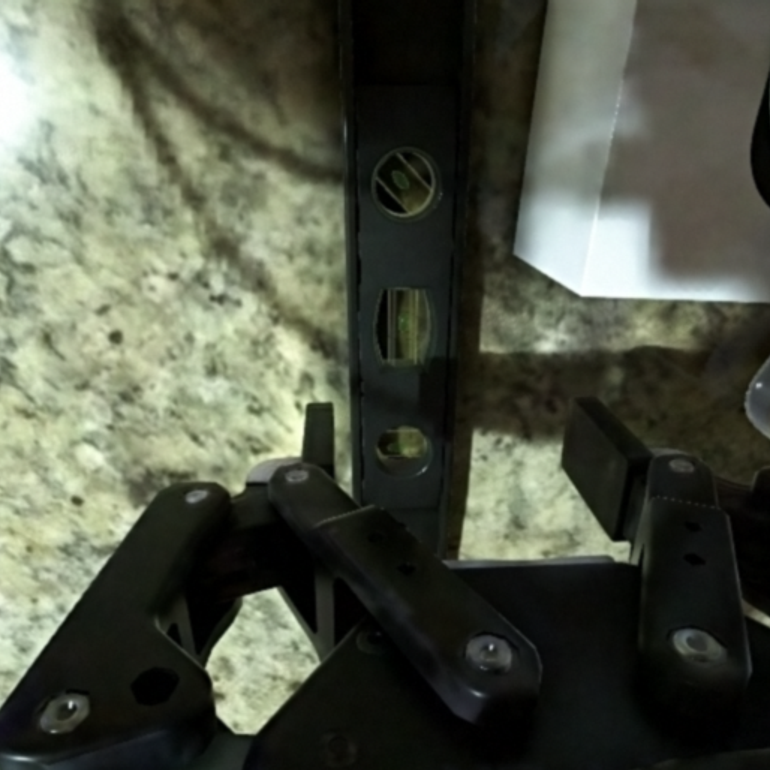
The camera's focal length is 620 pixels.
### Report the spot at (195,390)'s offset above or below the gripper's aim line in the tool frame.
down by 0.016 metres

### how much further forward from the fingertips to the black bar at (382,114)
0.052 metres

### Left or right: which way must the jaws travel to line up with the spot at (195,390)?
left

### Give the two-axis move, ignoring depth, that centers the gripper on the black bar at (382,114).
left by 0.015 metres, up by 0.078 metres

